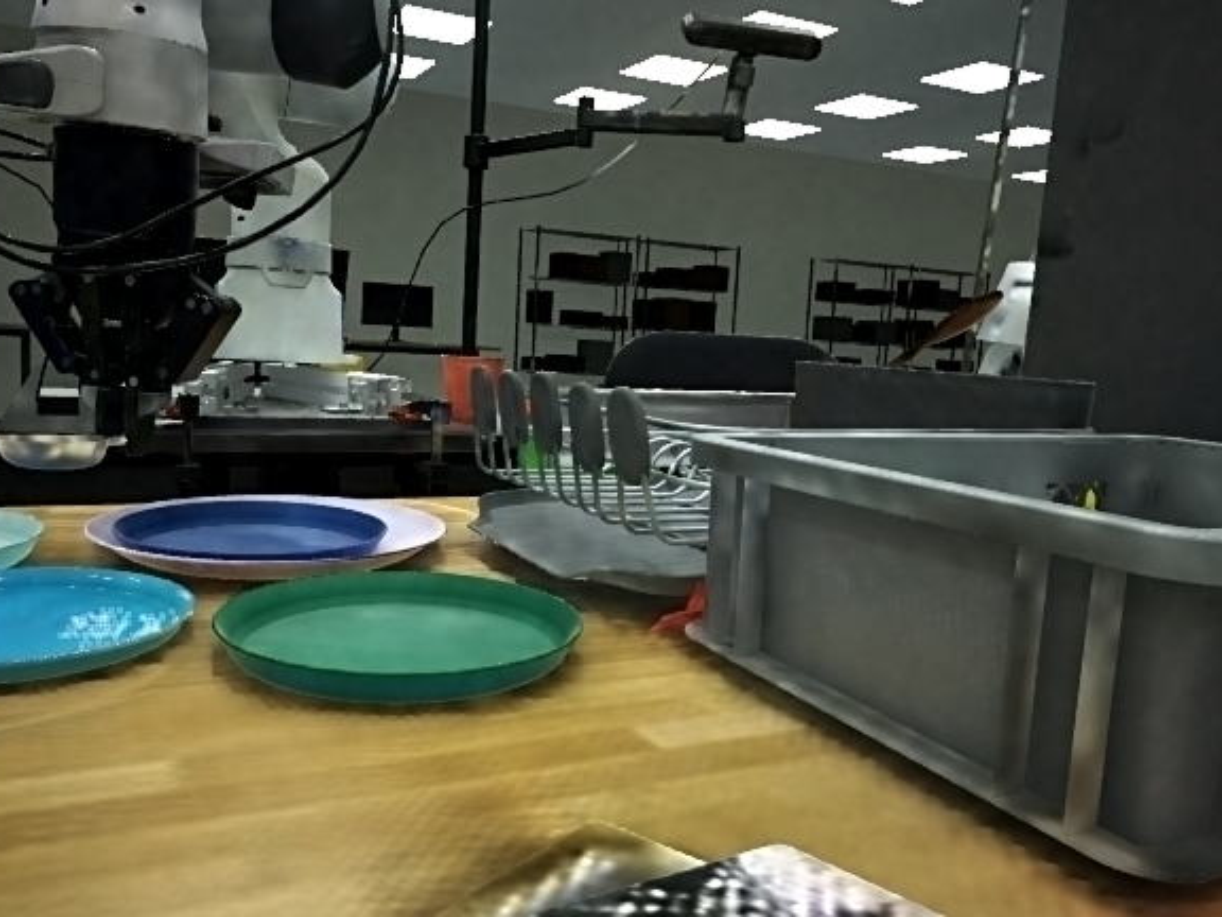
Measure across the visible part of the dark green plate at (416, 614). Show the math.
True size ~ 18.1 cm
Edges: (218, 637), (577, 637)
Size in pixels = 577 - 218 = 359 px
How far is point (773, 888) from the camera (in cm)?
28.5
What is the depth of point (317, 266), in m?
1.182
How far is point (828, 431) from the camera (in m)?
0.610
